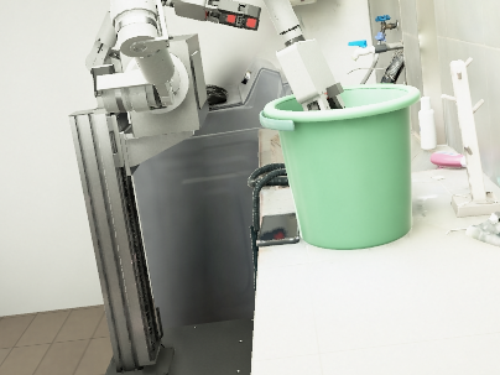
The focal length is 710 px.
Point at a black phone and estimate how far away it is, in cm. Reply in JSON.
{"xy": [277, 224], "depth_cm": 156.7}
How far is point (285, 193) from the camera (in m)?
1.845
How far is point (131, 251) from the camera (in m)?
2.067
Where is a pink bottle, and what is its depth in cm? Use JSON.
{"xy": [441, 156], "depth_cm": 187.5}
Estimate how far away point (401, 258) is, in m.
1.319
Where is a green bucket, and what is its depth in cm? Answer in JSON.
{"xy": [359, 191], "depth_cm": 135.0}
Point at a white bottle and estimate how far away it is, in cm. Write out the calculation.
Pixel: (430, 136)
Edge pixels: (426, 110), (429, 149)
Span in the image = √((429 - 426)² + (149 - 110)²) = 39 px
Real span ≈ 11.7 cm
Depth = focal length · real span / span in the image = 710 · 11.7 / 39 = 213.0 cm
